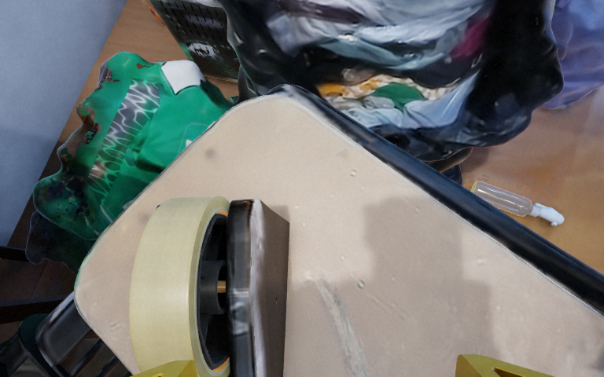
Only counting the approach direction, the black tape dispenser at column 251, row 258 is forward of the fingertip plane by 89 mm.
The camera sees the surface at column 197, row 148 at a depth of 282 mm.
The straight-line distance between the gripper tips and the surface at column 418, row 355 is 165 mm.
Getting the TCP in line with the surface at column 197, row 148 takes 93 mm left and 4 mm up.
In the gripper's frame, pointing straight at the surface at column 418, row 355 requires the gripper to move down.
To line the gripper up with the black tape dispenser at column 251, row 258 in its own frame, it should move 33 mm left and 23 mm down.
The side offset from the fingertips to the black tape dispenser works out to 33 mm left.
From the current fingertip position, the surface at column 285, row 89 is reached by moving 26 mm left, 45 mm up and 249 mm forward.
